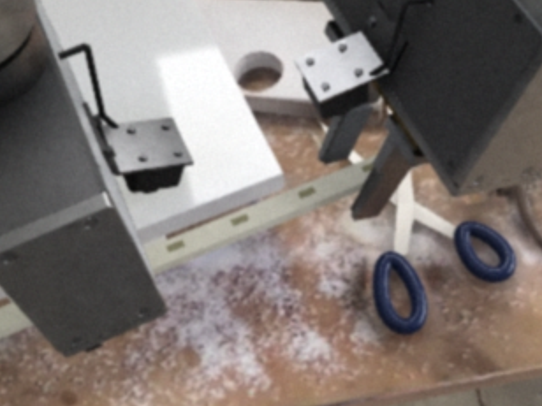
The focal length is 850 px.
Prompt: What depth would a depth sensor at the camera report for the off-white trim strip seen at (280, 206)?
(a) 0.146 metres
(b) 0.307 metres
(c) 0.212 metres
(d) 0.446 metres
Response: (d)

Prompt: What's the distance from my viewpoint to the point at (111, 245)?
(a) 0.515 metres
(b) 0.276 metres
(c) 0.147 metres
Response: (b)

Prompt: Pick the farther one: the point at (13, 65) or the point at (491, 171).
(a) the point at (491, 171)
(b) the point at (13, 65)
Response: (a)

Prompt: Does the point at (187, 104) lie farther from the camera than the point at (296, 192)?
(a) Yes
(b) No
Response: (a)

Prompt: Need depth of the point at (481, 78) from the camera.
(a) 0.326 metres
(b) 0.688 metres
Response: (a)

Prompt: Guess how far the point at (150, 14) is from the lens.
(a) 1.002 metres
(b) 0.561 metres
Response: (b)

